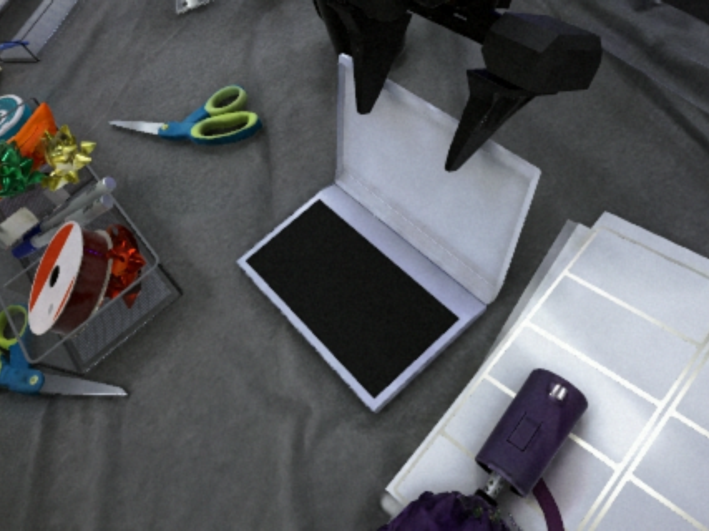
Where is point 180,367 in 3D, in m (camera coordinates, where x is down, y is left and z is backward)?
(0.086, 0.147, -0.463)

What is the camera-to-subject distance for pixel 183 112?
0.634 meters

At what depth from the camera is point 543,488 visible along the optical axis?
1.143 ft

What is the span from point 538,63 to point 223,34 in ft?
1.743

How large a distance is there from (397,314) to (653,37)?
0.352 m

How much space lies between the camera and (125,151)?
0.623 metres

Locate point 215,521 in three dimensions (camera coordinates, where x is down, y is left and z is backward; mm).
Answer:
(183, 99, -392)

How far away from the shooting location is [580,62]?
0.286 metres

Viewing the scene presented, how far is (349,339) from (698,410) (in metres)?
0.236

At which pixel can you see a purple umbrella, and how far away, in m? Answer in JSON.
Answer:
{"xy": [550, 405], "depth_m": 0.340}

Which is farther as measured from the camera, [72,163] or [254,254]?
[72,163]

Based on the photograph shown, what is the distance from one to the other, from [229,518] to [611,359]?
28.8cm

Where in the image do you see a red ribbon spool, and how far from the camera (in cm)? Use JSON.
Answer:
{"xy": [60, 281], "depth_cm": 45.0}

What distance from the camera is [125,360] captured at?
18.85 inches

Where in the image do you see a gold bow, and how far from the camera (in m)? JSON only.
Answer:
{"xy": [53, 151], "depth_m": 0.522}

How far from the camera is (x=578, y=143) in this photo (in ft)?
1.576

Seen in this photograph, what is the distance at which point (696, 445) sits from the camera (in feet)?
1.120

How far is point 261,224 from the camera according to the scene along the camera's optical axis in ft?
1.701

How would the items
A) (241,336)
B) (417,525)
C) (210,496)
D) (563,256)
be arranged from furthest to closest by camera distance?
1. (241,336)
2. (563,256)
3. (210,496)
4. (417,525)

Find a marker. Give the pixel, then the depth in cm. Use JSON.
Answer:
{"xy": [87, 211], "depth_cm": 49.9}

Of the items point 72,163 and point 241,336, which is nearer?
point 241,336
